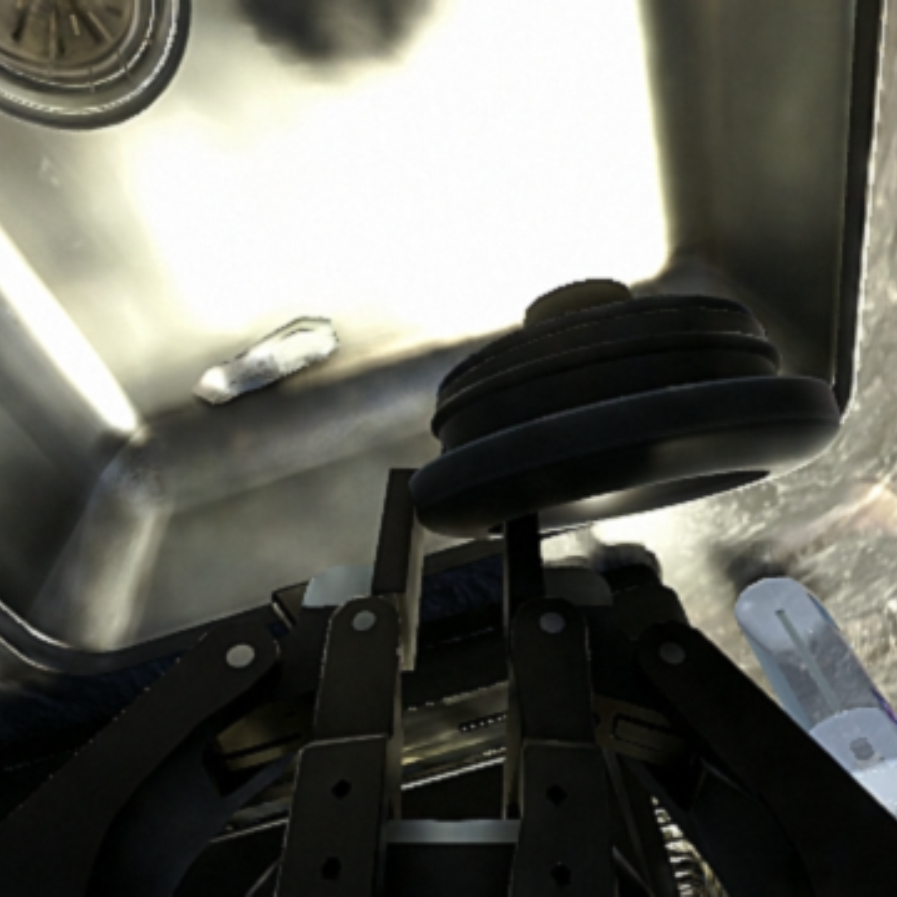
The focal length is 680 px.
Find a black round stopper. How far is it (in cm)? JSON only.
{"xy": [691, 427], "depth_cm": 10.5}
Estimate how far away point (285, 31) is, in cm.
30.1
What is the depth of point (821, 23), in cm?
22.3
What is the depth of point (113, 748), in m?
0.095
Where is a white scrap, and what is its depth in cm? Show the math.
Location: (237, 377)
Edge pixels: (192, 390), (333, 328)
Size in pixels = √((333 − 192)² + (390 − 328)²) = 154 px
Actual size ≈ 9.4 cm
Depth = focal length × actual size ÷ size in pixels = 680 × 9.4 ÷ 154 = 41.5 cm
